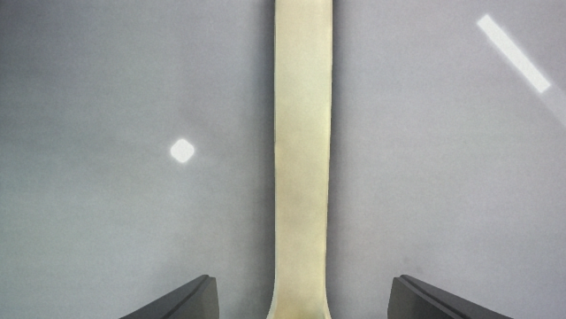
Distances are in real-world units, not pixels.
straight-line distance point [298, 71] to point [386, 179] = 3.6 centimeters
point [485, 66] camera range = 12.5 centimeters
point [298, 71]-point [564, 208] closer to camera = point [298, 71]
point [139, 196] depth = 13.7 centimeters
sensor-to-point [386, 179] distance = 13.6 centimeters
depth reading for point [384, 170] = 13.5 centimeters
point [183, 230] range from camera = 14.2 centimeters
